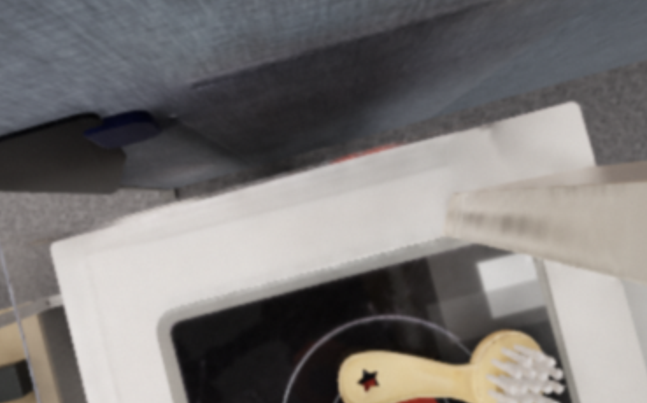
Which is at less depth: the spot at 447,349 or the spot at 355,97? Answer: The spot at 447,349.
Which is at less depth: the spot at 423,219 or the spot at 577,91? Answer: The spot at 423,219.
Which is at less depth: the spot at 458,55 or the spot at 237,23? Answer: The spot at 237,23.
Need depth of the yellow brush seen at 493,370 from the camera. Answer: 20.4cm.
